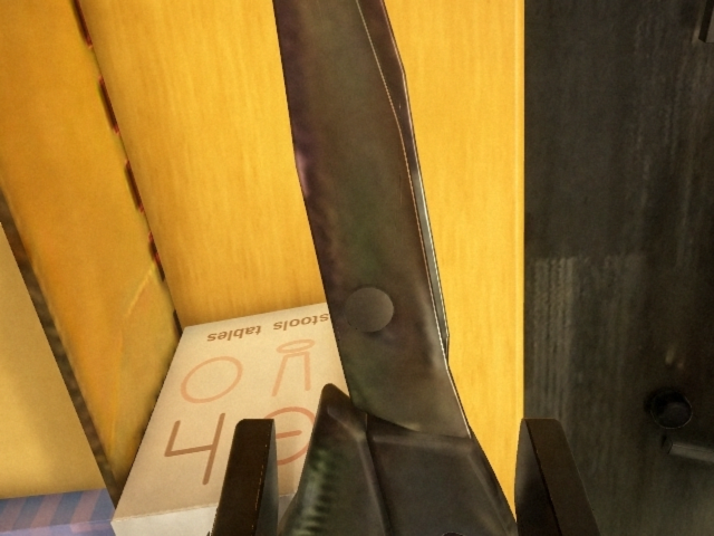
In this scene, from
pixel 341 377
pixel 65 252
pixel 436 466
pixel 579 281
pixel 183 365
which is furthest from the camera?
pixel 579 281

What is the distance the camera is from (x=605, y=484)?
1541 millimetres

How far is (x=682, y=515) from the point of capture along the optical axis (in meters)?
1.57

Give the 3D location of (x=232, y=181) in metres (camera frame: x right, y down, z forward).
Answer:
(-0.038, -0.027, 0.255)

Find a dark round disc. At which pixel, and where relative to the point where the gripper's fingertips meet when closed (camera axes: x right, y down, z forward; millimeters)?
[664, 408], offset (515, 203, 1257)

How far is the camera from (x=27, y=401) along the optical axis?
0.29m

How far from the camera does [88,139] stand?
22.3 centimetres

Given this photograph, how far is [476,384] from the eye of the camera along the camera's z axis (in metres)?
0.29

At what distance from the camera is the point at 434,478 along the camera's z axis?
0.479 ft

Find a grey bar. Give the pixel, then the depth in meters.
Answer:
[678, 443], 1.469 meters

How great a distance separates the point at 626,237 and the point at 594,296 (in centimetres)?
11.3

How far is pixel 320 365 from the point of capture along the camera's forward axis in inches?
9.41

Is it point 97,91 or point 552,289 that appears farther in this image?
point 552,289

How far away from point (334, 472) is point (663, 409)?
138.7cm

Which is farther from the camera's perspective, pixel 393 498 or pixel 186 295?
pixel 186 295

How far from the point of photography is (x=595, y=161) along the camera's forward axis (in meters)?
1.26

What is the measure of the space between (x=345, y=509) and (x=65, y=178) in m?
0.11

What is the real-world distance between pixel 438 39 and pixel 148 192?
0.10m

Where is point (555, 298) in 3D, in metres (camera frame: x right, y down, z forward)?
(0.325, 0.050, 1.366)
